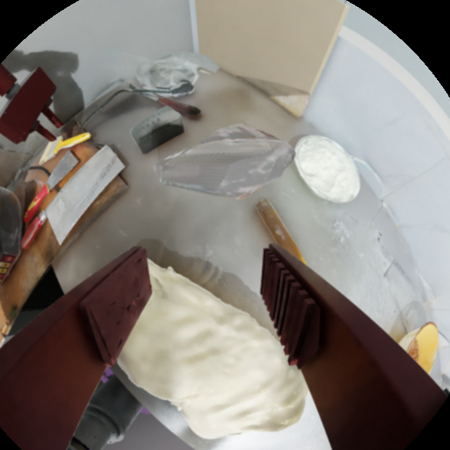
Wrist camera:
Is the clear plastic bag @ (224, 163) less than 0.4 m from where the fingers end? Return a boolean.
True
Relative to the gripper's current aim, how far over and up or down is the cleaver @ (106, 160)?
Left by 0.222 m; up by 0.110 m
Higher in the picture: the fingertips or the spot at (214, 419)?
The fingertips
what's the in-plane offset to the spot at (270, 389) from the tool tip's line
Right by 0.077 m; down by 0.199 m
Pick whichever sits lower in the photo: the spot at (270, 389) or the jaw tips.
The spot at (270, 389)
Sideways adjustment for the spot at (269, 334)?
Right by 0.080 m
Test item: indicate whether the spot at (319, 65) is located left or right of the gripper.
Right
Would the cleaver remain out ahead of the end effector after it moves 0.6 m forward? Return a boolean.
False
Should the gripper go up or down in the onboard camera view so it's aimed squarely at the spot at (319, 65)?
Up
